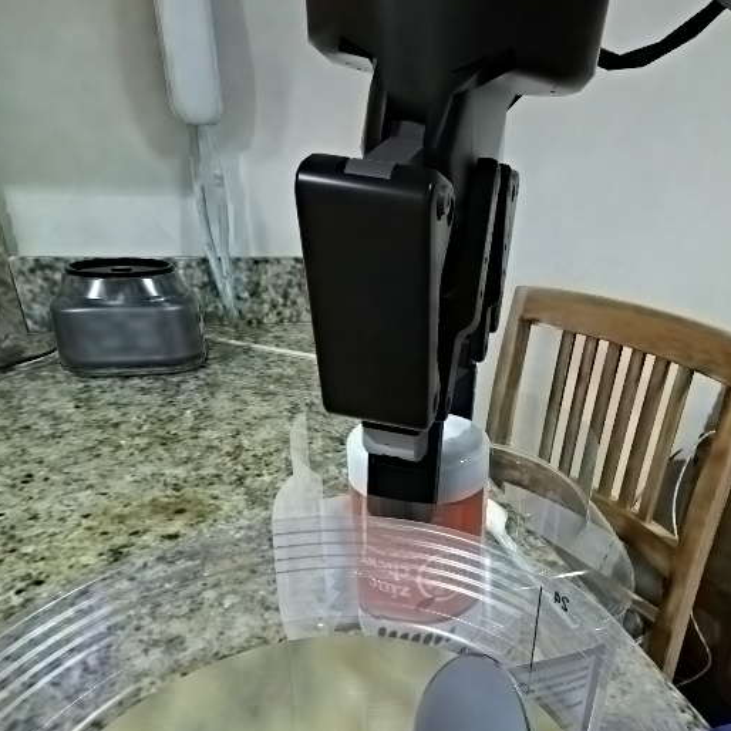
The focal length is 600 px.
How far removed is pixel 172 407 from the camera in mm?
713

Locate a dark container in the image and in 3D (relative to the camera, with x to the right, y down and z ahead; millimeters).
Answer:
(110,329), at (-287, -25, 804)

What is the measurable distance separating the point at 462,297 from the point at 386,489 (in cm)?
6.3

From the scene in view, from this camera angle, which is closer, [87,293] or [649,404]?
[87,293]

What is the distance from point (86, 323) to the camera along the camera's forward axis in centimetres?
80.0

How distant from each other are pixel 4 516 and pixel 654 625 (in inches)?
32.49

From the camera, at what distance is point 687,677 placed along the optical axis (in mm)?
1389

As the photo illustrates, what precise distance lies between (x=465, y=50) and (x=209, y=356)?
792mm

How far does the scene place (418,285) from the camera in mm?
128

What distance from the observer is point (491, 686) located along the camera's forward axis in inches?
4.17

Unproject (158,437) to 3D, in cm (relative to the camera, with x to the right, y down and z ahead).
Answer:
(-19.3, 8.2, 63.5)

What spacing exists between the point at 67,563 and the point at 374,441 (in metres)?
0.351

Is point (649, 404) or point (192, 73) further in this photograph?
point (192, 73)

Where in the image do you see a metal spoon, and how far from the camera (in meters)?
(471, 720), 0.112 meters

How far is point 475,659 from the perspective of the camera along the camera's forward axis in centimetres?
10.7

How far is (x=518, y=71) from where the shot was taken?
0.150m

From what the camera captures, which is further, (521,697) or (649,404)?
(649,404)

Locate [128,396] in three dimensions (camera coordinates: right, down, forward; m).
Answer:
(-0.255, 0.050, 0.749)

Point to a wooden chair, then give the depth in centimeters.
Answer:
(723, 366), 75.2 centimeters

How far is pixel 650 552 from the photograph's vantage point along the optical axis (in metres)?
0.840
